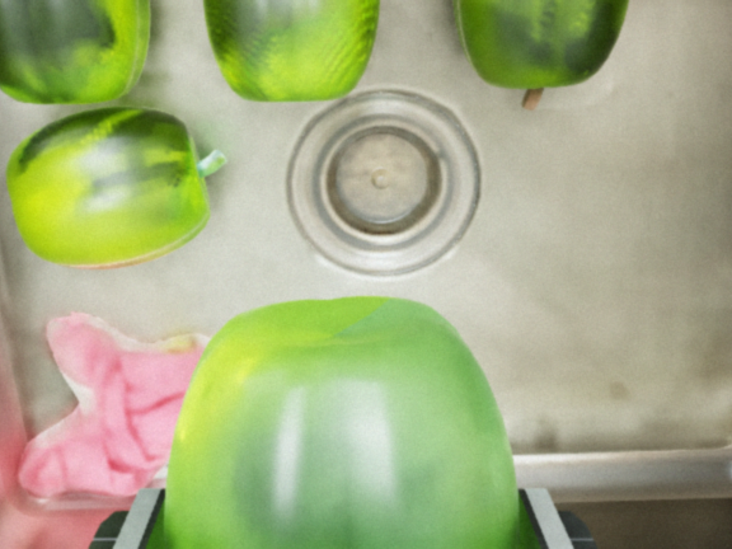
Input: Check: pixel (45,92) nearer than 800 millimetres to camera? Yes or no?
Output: Yes
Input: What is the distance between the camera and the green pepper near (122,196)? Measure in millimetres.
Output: 381
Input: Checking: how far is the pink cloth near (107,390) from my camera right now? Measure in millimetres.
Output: 485
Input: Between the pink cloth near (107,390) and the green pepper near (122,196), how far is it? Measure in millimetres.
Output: 157
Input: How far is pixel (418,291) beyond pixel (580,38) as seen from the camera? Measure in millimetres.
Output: 137
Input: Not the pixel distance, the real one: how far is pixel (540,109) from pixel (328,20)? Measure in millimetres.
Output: 157
